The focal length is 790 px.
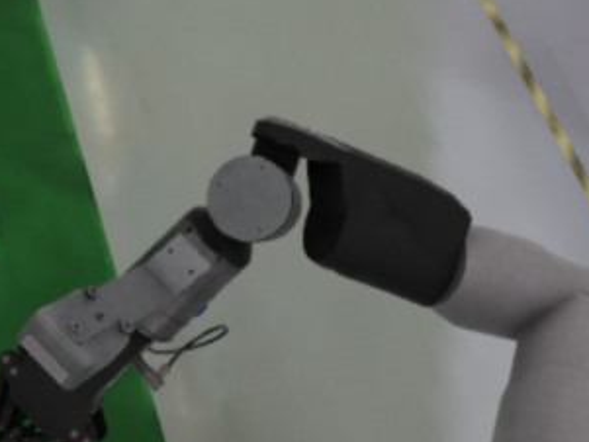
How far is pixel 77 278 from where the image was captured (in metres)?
0.920

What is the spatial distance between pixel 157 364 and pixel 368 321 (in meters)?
0.503

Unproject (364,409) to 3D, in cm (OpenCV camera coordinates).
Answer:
(16.2, 42.4, 178.3)

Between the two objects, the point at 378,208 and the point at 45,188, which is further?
the point at 45,188

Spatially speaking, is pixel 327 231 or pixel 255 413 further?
pixel 255 413

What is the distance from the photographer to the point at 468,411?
1.865m

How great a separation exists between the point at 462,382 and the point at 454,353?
74 mm

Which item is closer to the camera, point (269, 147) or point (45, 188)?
point (269, 147)

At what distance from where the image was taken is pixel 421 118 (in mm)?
2232

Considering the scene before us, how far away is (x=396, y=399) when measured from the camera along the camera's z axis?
1818 millimetres

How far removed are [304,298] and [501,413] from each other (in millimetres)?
1311

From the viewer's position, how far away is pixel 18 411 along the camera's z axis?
0.594 m

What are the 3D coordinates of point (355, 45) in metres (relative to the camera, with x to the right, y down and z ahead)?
(0.178, -0.505, 2.271)

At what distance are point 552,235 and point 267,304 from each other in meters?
0.895

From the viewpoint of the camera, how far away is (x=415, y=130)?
220.5 centimetres

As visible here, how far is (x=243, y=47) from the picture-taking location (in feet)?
6.991

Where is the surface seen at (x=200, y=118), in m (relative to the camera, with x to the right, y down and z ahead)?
(-0.226, -0.254, 1.987)

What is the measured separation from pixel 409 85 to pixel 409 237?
174.4cm

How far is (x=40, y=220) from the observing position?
937 millimetres

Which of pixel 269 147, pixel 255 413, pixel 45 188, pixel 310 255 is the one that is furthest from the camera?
pixel 255 413

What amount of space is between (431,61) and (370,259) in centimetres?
186.9

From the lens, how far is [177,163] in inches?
75.17

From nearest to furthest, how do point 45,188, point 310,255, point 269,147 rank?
1. point 269,147
2. point 310,255
3. point 45,188
